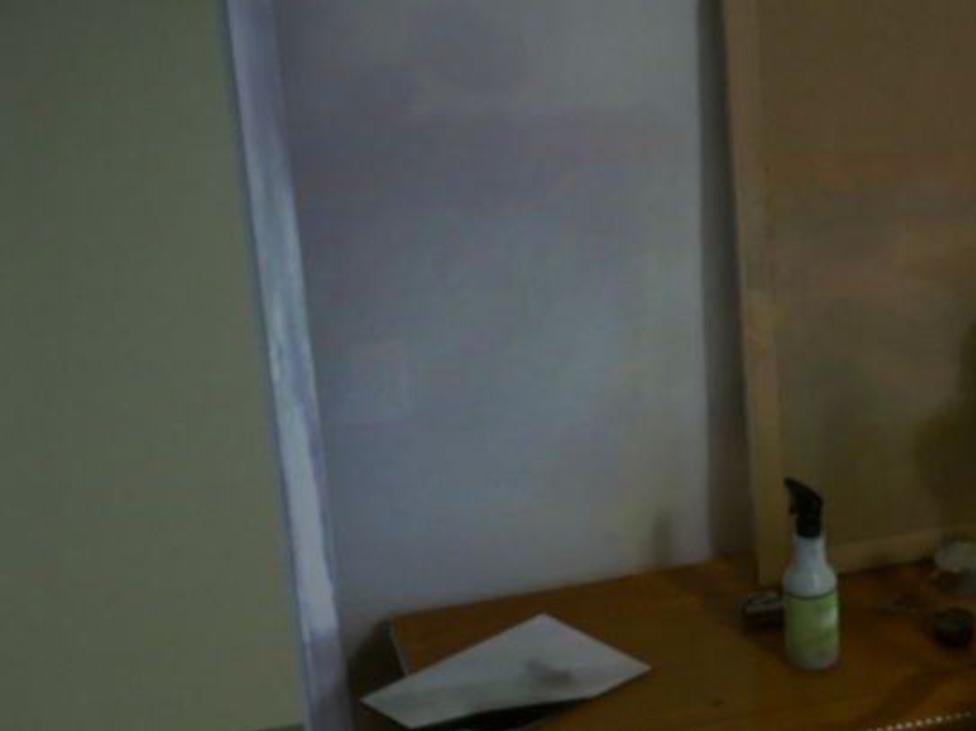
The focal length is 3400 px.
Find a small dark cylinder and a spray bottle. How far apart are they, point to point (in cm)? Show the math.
Small dark cylinder: at (948, 615), depth ≈ 453.6 cm
Spray bottle: at (815, 645), depth ≈ 444.9 cm
Offset across the image ≈ 18.8 cm
Depth offset = 453.6 − 444.9 = 8.7 cm
Total distance = √(offset across the image² + depth offset²) = √(18.8² + 8.7²) = 20.7 cm
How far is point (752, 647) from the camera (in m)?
4.532
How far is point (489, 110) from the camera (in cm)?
436.8
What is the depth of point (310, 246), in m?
4.402
